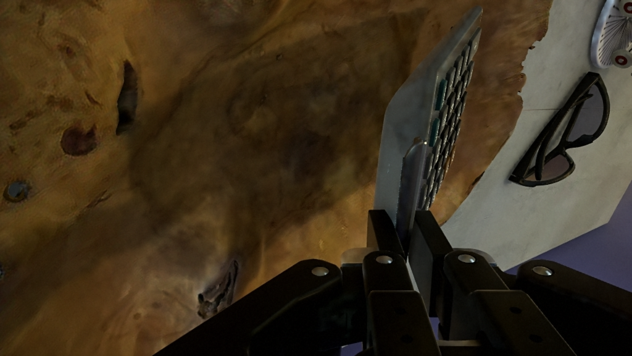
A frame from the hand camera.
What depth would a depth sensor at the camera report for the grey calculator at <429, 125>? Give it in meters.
0.14 m.
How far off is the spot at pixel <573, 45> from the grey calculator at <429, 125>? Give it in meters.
0.36 m or so.
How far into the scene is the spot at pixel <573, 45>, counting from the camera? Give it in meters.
About 0.42 m from the camera.
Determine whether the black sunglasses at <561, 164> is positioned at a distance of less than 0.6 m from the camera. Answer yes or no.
yes
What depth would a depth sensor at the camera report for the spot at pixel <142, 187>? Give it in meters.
Around 0.19 m.
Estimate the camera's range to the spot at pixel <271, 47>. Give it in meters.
Depth: 0.21 m.
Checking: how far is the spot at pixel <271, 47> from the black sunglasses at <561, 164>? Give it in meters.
Just about 0.39 m.
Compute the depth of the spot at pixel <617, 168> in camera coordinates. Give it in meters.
Roughly 0.70 m from the viewpoint.
